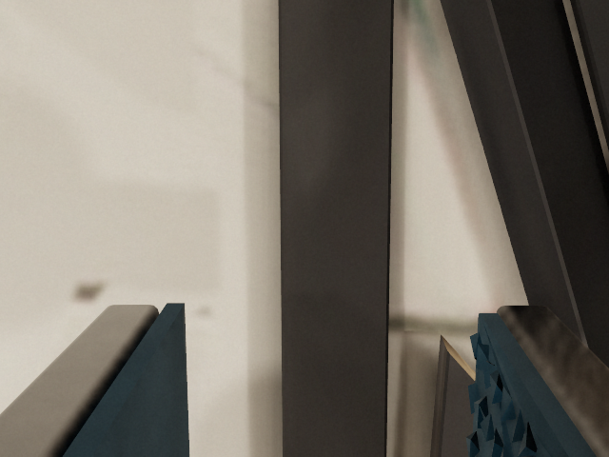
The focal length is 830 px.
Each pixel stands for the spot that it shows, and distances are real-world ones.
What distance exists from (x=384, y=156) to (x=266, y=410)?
5.7cm

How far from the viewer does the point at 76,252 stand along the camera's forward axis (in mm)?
159

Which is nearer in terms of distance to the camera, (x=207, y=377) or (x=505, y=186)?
(x=505, y=186)

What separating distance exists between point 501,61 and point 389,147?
0.02 metres

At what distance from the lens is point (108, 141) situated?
15.5 centimetres

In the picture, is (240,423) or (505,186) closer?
(505,186)

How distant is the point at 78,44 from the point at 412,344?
0.275ft

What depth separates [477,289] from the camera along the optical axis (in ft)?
0.52

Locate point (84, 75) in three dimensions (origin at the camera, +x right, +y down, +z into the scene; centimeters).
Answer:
(-4.0, -2.8, 15.3)

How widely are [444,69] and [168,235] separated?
2.35 inches

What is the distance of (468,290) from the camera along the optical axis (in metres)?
0.16

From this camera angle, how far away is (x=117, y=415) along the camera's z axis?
0.06m

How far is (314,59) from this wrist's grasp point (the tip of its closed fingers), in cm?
6.5

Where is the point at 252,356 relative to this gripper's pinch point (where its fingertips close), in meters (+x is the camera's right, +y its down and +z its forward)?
(-0.013, 0.007, 0.067)

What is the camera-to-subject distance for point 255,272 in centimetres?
15.9

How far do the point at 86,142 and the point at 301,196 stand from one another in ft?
0.14

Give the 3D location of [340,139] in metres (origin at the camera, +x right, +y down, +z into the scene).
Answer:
(0.006, -0.015, 0.143)

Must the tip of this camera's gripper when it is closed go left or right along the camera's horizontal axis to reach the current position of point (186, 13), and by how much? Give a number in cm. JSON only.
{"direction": "left", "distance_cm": 2.4}

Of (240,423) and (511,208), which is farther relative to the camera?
(240,423)

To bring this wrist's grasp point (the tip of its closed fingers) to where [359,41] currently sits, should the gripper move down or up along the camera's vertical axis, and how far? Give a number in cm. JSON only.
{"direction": "up", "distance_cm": 5.0}

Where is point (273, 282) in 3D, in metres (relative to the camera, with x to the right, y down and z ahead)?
(-0.006, 0.010, 0.159)

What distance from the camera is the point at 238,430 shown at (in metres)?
0.17

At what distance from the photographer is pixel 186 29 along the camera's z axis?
15.1 cm

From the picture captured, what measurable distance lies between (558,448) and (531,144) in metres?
0.08

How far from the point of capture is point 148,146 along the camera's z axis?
0.15 m
